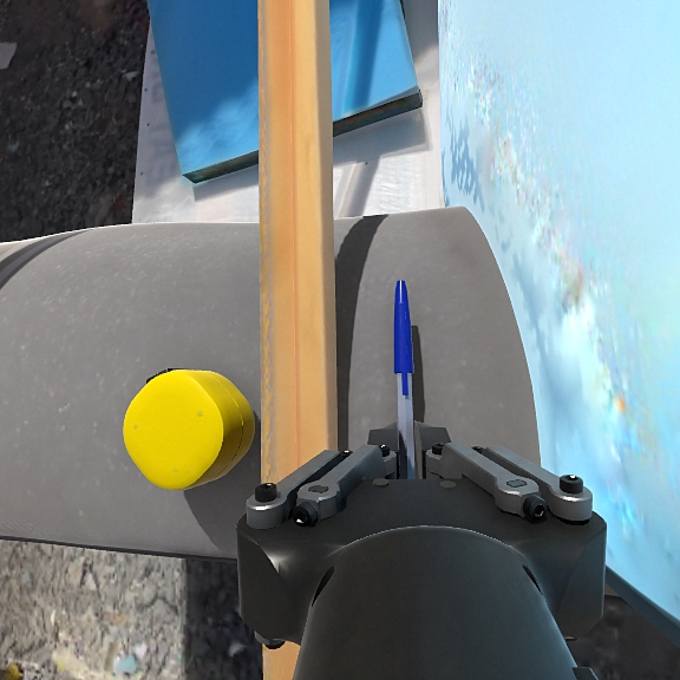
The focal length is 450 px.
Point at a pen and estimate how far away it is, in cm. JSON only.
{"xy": [406, 448], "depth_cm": 22.1}
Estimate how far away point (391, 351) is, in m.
0.262
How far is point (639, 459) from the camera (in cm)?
14.5
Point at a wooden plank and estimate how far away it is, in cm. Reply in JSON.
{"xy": [305, 91], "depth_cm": 23.4}
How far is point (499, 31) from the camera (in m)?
0.228
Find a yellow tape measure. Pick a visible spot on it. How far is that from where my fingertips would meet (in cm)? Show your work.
Where the fingertips would meet: at (405, 426), depth ≈ 23.1 cm
Yellow tape measure: at (211, 429), depth ≈ 23.4 cm
Forward = object depth - fingertip depth = 23.4 - 23.1 = 0.3 cm
Right of the fingertips ≈ -10.0 cm
Down from the fingertips ≈ 0.2 cm
Distance = √(forward² + right² + down²) = √(0.3² + (-10.0)² + 0.2²) = 10.0 cm
